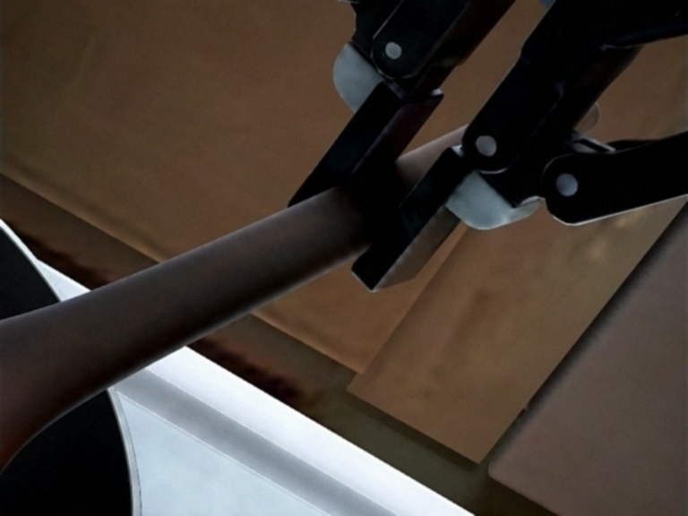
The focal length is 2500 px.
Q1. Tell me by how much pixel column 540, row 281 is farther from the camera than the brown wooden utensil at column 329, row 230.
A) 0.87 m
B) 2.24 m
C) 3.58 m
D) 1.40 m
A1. D

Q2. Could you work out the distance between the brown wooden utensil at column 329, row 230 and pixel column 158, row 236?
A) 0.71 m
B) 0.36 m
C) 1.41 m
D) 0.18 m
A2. C

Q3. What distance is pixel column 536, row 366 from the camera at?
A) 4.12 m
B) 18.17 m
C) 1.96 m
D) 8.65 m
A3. C

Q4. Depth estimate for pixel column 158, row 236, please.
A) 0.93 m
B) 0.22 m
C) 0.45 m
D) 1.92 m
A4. D

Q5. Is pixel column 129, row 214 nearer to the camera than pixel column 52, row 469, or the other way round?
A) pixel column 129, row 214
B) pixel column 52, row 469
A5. B

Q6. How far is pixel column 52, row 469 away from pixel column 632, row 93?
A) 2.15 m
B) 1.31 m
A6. B

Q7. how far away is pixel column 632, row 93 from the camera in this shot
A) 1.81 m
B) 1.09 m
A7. A

